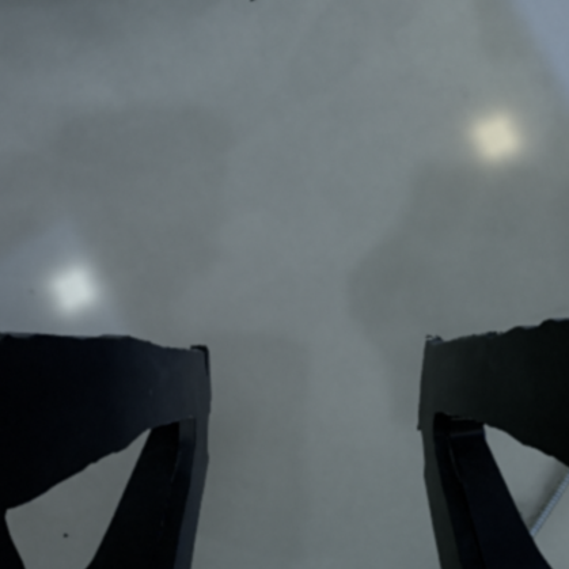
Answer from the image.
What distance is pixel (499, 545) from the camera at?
About 0.057 m.
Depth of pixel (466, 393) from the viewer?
About 0.058 m.
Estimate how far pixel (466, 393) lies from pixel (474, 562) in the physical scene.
About 0.022 m.
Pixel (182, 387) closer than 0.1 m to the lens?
Yes.
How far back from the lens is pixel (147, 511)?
About 0.064 m.
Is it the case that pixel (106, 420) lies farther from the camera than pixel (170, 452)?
No.
